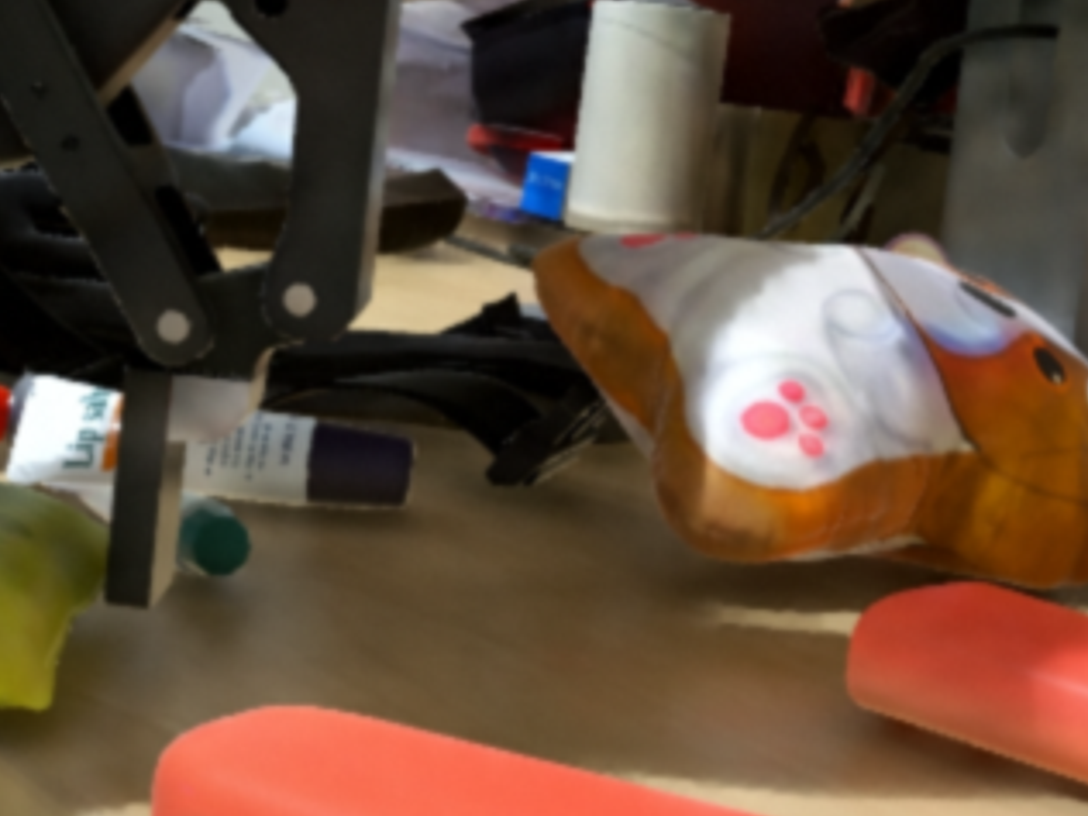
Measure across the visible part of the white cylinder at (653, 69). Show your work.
Real size: about 6.6 cm
Opposite edges: (585, 60), (722, 78)
Size in pixels = sqrt((722 - 585)^2 + (78 - 60)^2) = 138 px
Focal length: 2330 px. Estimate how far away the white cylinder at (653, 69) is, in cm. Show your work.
Depth = focal length * real size / size in pixels = 2330 * 6.6 / 138 = 111.4 cm
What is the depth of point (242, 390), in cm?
35.1
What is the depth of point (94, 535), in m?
0.380
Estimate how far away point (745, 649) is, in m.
0.408
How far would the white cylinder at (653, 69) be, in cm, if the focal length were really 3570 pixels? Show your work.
Depth = focal length * real size / size in pixels = 3570 * 6.6 / 138 = 170.7 cm
